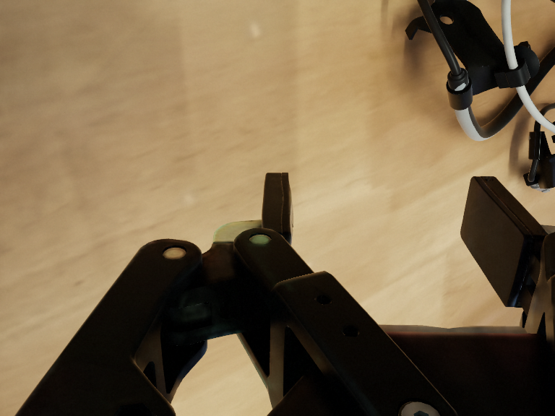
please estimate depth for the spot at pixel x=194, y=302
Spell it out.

one hundred fourteen millimetres

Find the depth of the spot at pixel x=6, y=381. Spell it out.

two hundred eleven millimetres

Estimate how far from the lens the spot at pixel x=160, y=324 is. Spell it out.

ninety-nine millimetres

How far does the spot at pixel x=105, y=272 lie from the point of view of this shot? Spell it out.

two hundred eighteen millimetres

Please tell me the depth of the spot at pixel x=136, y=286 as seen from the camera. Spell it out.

one hundred three millimetres

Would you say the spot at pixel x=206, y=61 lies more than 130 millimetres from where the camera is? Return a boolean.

true

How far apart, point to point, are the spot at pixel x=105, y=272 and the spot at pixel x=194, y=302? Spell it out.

one hundred seventeen millimetres

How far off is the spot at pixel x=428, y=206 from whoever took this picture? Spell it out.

three hundred thirty-five millimetres

